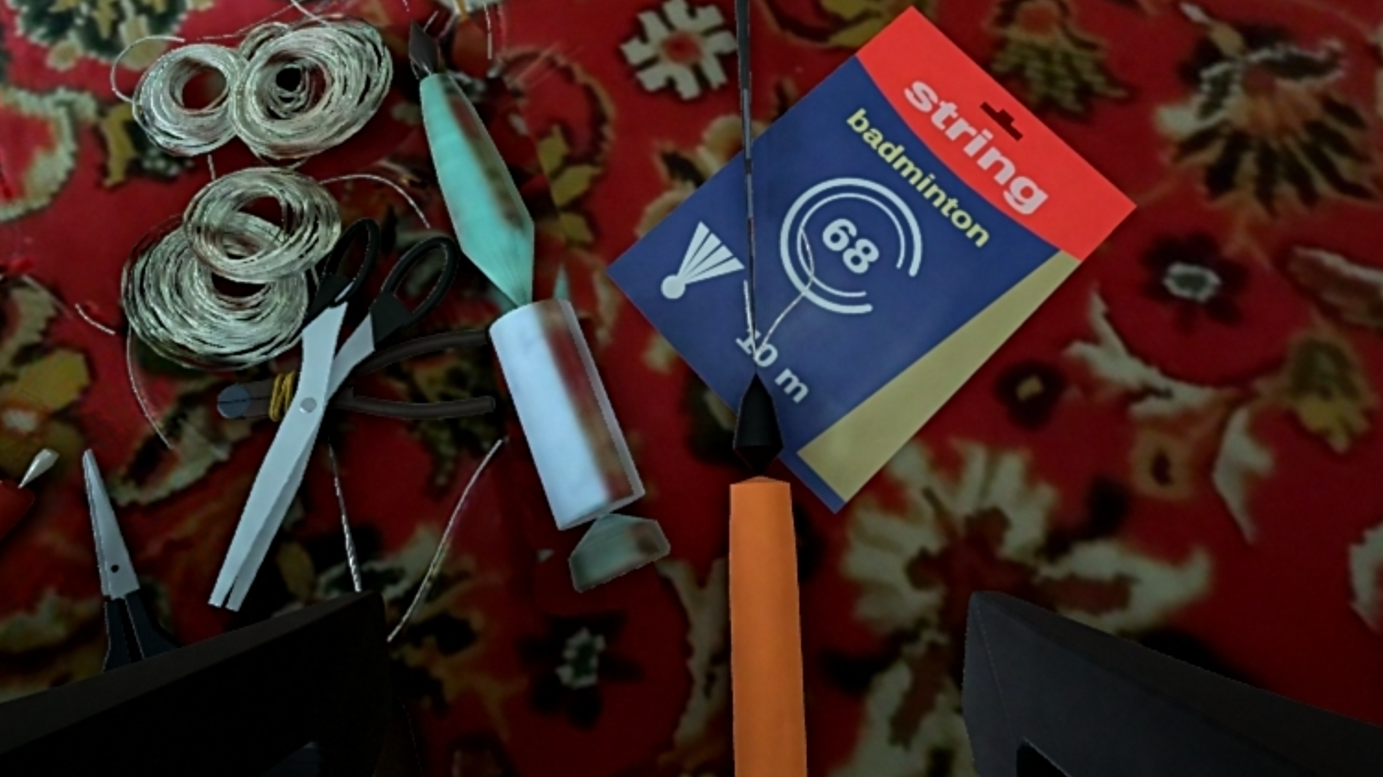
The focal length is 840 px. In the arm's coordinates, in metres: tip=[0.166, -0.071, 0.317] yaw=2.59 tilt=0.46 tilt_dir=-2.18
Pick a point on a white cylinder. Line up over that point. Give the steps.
White cylinder: pixel (571, 398)
Where the gripper would land: (685, 548)
Error right in the picture ≈ -0.040 m
Error up in the picture ≈ 0.051 m
Picture right, in the arm's axes = (cos(yaw), sin(yaw)) = (cos(2.59), sin(2.59)) = (-0.852, 0.524)
Picture up, in the arm's axes = (-sin(yaw), cos(yaw)) = (-0.524, -0.852)
Move = error right × picture right + error up × picture up = -0.040 × (-0.852, 0.524) + 0.051 × (-0.524, -0.852) = (0.007, -0.064) m
New position = tip + move = (0.166, -0.071) + (0.007, -0.064) = (0.173, -0.135) m
Distance to move = √(0.007² + (-0.064)²) = 0.064 m
Lined up to begin with (within 0.02 m)? 0.064 ≥ 0.02, so no
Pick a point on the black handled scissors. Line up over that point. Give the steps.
Black handled scissors: pixel (282, 483)
Where the gripper would land: (685, 548)
Error right in the picture ≈ -0.143 m
Error up in the picture ≈ 0.024 m
Picture right, in the arm's axes = (cos(yaw), sin(yaw)) = (cos(2.59), sin(2.59)) = (-0.852, 0.524)
Picture up, in the arm's axes = (-sin(yaw), cos(yaw)) = (-0.524, -0.852)
Move = error right × picture right + error up × picture up = -0.143 × (-0.852, 0.524) + 0.024 × (-0.524, -0.852) = (0.109, -0.095) m
New position = tip + move = (0.166, -0.071) + (0.109, -0.095) = (0.275, -0.166) m
Distance to move = √(0.109² + (-0.095)²) = 0.145 m
Lined up to begin with (within 0.02 m)? 0.145 ≥ 0.02, so no
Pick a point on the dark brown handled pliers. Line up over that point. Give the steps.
Dark brown handled pliers: pixel (441, 341)
Where the gripper would land: (685, 548)
Error right in the picture ≈ -0.093 m
Error up in the picture ≈ 0.077 m
Picture right, in the arm's axes = (cos(yaw), sin(yaw)) = (cos(2.59), sin(2.59)) = (-0.852, 0.524)
Picture up, in the arm's axes = (-sin(yaw), cos(yaw)) = (-0.524, -0.852)
Move = error right × picture right + error up × picture up = -0.093 × (-0.852, 0.524) + 0.077 × (-0.524, -0.852) = (0.039, -0.114) m
New position = tip + move = (0.166, -0.071) + (0.039, -0.114) = (0.205, -0.185) m
Distance to move = √(0.039² + (-0.114)²) = 0.120 m
Lined up to begin with (within 0.02 m)? 0.120 ≥ 0.02, so no
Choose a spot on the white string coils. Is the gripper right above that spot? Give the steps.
White string coils: pixel (244, 118)
Where the gripper would land: (685, 548)
Error right in the picture ≈ -0.171 m
Error up in the picture ≈ 0.161 m
Picture right, in the arm's axes = (cos(yaw), sin(yaw)) = (cos(2.59), sin(2.59)) = (-0.852, 0.524)
Picture up, in the arm's axes = (-sin(yaw), cos(yaw)) = (-0.524, -0.852)
Move = error right × picture right + error up × picture up = -0.171 × (-0.852, 0.524) + 0.161 × (-0.524, -0.852) = (0.061, -0.227) m
New position = tip + move = (0.166, -0.071) + (0.061, -0.227) = (0.227, -0.298) m
Distance to move = √(0.061² + (-0.227)²) = 0.235 m
Lined up (within 0.02 m)? 0.235 ≥ 0.02, so no
